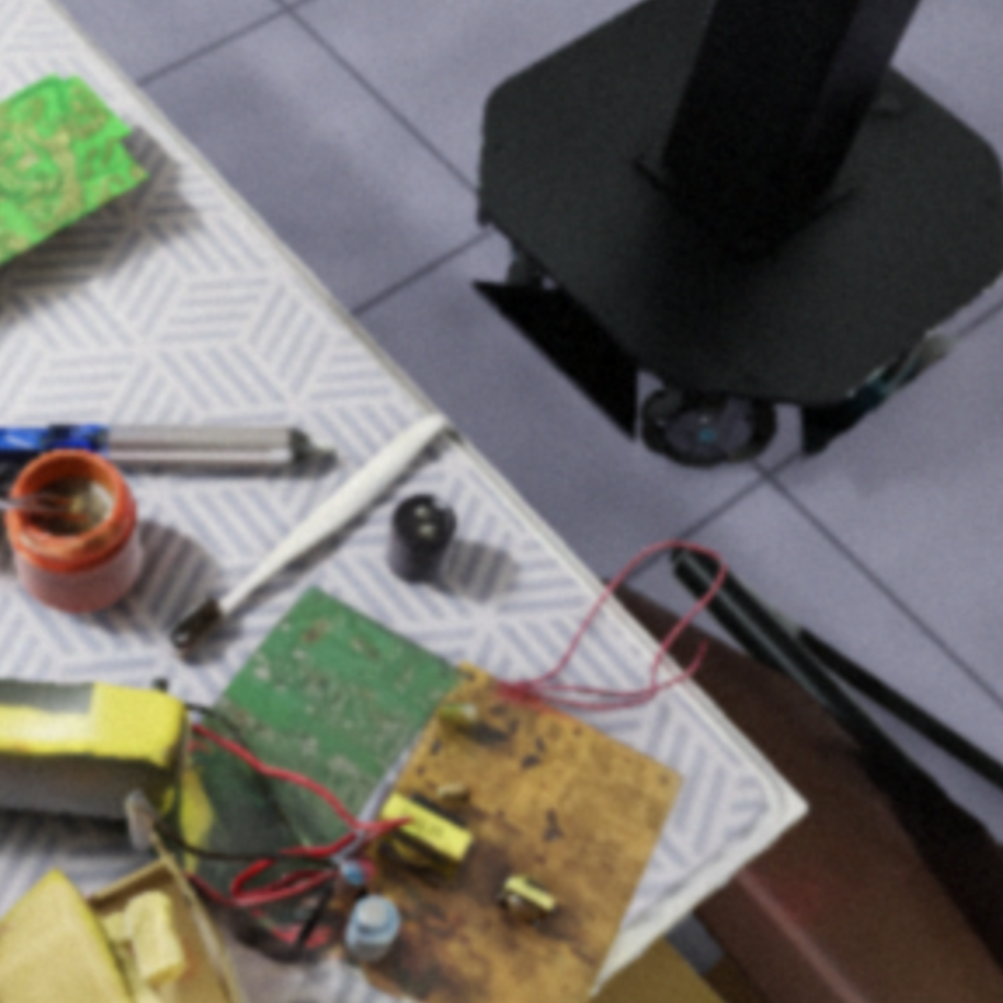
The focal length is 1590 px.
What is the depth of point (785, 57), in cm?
148.0
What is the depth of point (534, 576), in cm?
83.8
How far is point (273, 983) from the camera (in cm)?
72.3
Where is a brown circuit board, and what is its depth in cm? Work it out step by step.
Pixel: (492, 938)
Endpoints: (383, 807), (619, 930)
Span in pixels = √((619 − 383)² + (930 − 807)²) = 266 px
Physical span ≈ 12.8 cm
Distance from the camera = focal length × physical span / span in pixels = 1590 × 12.8 / 266 = 76.5 cm
